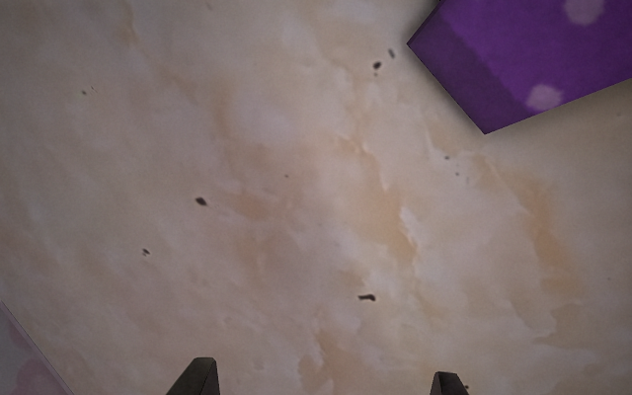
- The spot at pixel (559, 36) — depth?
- I'd estimate 138 mm.
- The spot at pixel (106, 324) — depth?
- I'd estimate 332 mm.
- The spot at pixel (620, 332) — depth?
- I'd estimate 190 mm.
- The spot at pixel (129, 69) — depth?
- I'd estimate 217 mm.
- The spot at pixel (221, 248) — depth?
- I'd estimate 252 mm.
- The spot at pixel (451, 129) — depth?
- I'd estimate 176 mm.
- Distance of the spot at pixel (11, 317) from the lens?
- The depth is 408 mm.
